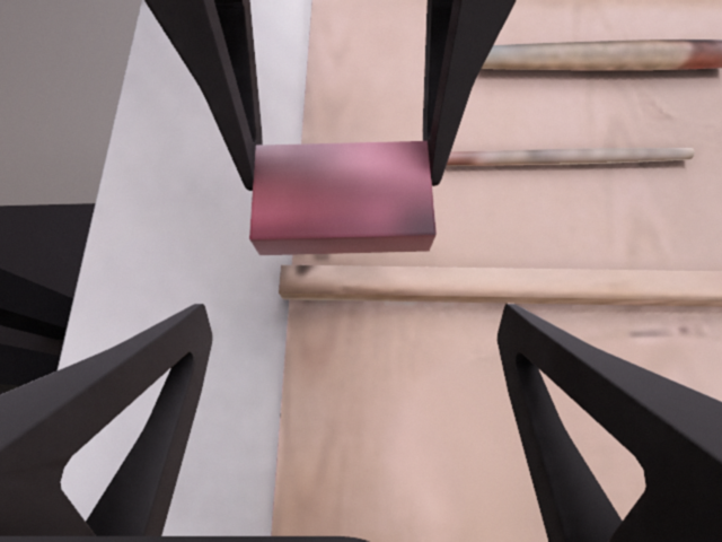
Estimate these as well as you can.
Which is more close to camera, the eraser at column 396, row 208 or the wooden stick at column 599, row 154?
the eraser
Tell me if pixel column 632, row 143 is nearer to the camera than 10 centimeters.
no
Okay, pixel column 566, row 206 versus pixel column 38, row 324: which one's closer to the camera?
pixel column 566, row 206
Of pixel column 608, row 235 and pixel column 324, row 35, which has the smaller depth?
pixel column 608, row 235
camera distance: pixel column 441, row 262 less than pixel column 91, row 409?
no
Estimate the distance that separates pixel column 91, row 409 and the wooden stick at column 599, row 154.
approximately 32.0 centimeters
